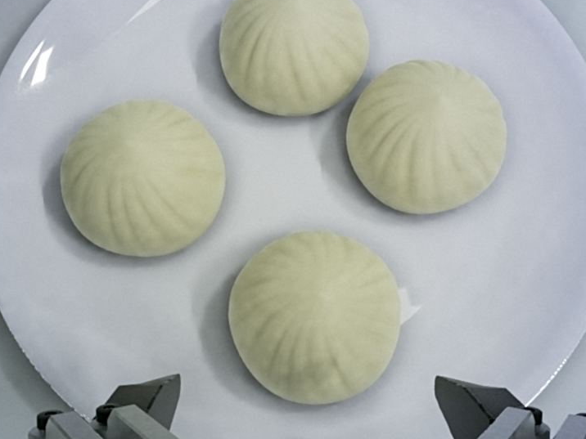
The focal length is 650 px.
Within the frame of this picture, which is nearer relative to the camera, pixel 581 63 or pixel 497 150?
pixel 497 150

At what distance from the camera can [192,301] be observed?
315mm

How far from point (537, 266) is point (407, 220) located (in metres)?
0.066

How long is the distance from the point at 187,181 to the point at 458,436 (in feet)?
0.529

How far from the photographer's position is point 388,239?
1.069 feet

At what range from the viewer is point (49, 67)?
34.1 centimetres

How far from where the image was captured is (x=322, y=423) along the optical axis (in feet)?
0.953

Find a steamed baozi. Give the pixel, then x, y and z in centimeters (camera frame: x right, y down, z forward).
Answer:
(306,287), at (0.5, 2.8, 26.4)

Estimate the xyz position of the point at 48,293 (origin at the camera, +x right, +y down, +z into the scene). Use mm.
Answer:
(-114, 35, 304)

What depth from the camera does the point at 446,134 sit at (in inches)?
11.51

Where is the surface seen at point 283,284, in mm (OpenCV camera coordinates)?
(-4, 27, 269)

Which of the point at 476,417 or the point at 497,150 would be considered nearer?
the point at 476,417

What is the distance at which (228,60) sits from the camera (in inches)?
12.98

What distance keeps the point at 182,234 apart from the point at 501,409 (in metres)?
0.173

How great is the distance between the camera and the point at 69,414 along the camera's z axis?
14.4 centimetres

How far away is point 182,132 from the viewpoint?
298mm

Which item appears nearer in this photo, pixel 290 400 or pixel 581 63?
pixel 290 400

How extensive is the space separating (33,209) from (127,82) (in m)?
0.085
